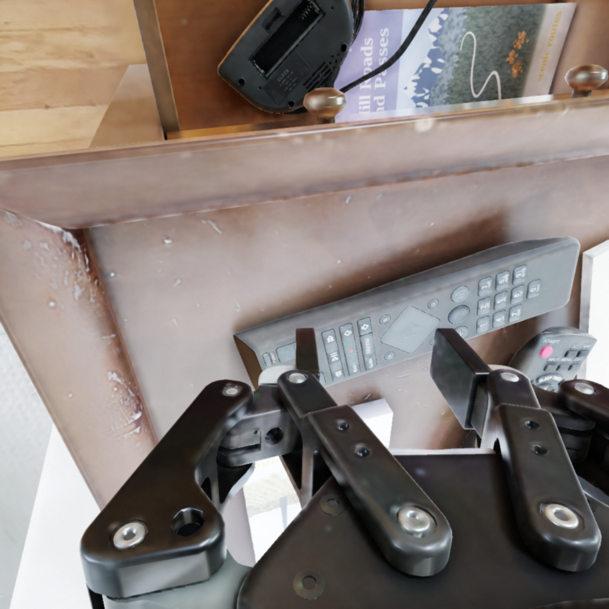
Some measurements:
Prompt: Tell me whether the surface at (579, 351) is closer to the camera than the surface at (435, 229). (yes/no)
Response: no

Prompt: Depth reading at the surface at (310, 44)? [m] Just the number.
Response: 0.305

Prompt: In this picture, how far from the camera is the surface at (38, 515)? [m] Just the number.
Response: 0.513

Prompt: Give me the depth of the surface at (468, 107). [m] Just the number.
Response: 0.311

Prompt: How far off is the surface at (310, 44) from the surface at (579, 351)? [m] Just the number.
Response: 0.276

Prompt: What distance separates the surface at (319, 606) from the camera? [m] Just the number.
Response: 0.065

